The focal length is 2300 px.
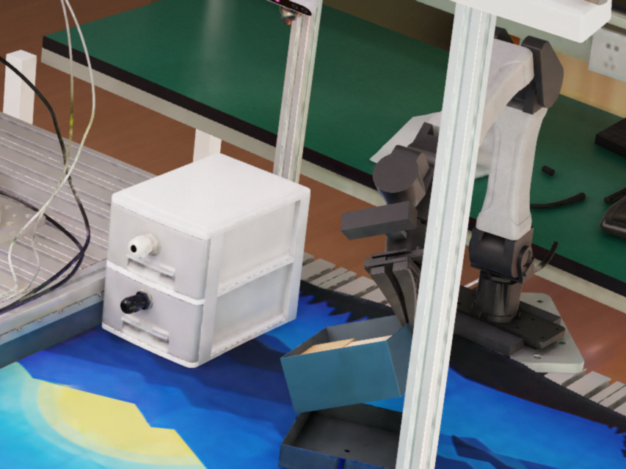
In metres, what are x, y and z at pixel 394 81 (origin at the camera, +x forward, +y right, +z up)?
(4.224, 0.150, 0.281)

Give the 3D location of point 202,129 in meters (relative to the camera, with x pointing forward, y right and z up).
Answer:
(4.033, -0.193, 0.185)

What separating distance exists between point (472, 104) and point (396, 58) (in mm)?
2173

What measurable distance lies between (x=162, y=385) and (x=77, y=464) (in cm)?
24.7

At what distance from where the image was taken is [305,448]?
2916 mm

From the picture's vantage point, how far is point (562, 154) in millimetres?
3983

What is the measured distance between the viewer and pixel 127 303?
307.8 cm

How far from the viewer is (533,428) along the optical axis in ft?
9.997

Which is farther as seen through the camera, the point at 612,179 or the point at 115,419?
the point at 612,179

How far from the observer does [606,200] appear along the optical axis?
12.445 feet

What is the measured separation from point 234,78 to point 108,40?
0.270m

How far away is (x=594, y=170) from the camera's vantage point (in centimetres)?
393.0

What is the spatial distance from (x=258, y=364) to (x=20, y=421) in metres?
0.370

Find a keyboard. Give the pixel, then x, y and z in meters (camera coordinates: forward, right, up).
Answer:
[618,139], at (4.025, 0.535, 0.167)

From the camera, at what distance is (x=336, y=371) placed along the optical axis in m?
2.797

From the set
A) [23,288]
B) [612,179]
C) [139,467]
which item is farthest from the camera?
[612,179]

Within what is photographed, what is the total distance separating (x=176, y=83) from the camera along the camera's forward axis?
4094 mm

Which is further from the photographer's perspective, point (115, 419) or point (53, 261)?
point (53, 261)
